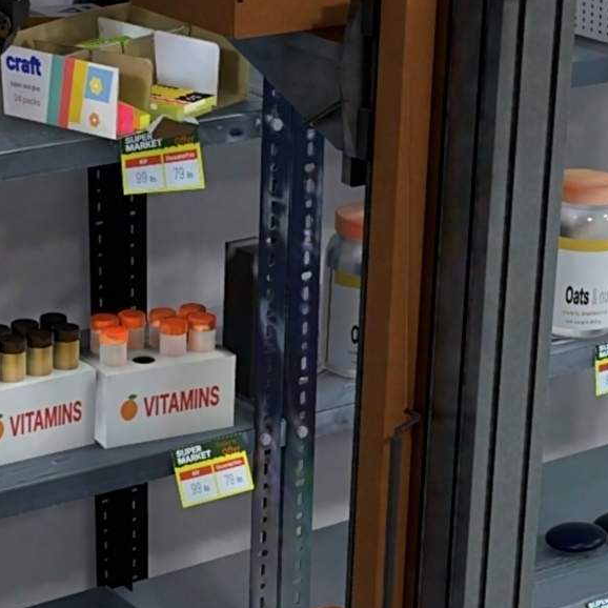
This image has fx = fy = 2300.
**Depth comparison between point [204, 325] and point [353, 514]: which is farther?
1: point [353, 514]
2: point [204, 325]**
2

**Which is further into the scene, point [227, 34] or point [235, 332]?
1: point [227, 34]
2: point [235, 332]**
2

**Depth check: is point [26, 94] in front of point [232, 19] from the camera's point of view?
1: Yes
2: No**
2

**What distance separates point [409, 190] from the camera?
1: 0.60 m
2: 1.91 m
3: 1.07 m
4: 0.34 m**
2

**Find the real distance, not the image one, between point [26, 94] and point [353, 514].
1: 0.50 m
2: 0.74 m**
2

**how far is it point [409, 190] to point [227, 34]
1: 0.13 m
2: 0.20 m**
2

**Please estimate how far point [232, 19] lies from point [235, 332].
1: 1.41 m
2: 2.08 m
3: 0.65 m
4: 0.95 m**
4

